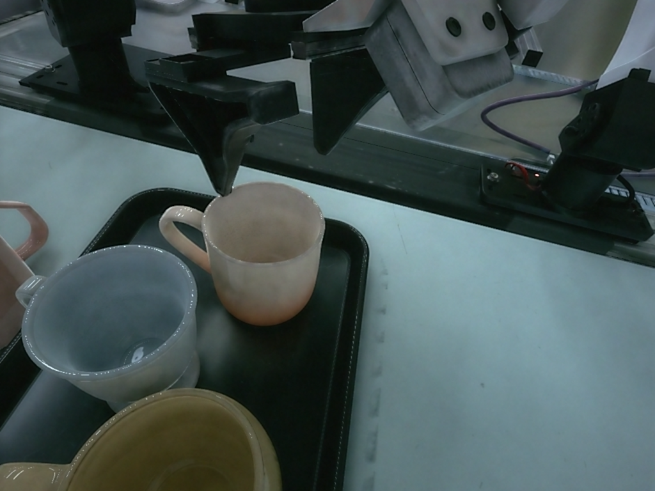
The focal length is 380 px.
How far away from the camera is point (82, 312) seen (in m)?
0.24

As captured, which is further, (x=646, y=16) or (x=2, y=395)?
(x=646, y=16)

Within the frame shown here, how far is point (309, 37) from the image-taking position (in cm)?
15.0

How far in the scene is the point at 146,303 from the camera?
0.879 feet

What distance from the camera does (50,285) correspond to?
0.21 meters

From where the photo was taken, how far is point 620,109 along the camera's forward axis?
13.48 inches

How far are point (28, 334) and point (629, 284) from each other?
517 millimetres

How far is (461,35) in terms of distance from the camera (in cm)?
11.9

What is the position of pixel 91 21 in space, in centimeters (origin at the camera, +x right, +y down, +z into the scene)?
(-25.9, -24.5, 41.2)

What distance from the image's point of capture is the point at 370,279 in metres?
0.37

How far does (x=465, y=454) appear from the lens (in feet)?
0.89

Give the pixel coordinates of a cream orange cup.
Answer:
(263, 258)

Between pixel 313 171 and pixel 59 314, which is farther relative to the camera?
pixel 313 171

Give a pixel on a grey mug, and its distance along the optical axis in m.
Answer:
[144,296], 0.264 m

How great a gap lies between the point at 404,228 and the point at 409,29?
30.8 cm

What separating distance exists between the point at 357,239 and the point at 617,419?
257 millimetres

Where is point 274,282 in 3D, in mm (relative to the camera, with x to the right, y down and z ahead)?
(-37, 26, 263)

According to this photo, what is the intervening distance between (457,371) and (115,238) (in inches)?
12.73

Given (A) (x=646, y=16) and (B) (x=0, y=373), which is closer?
(B) (x=0, y=373)
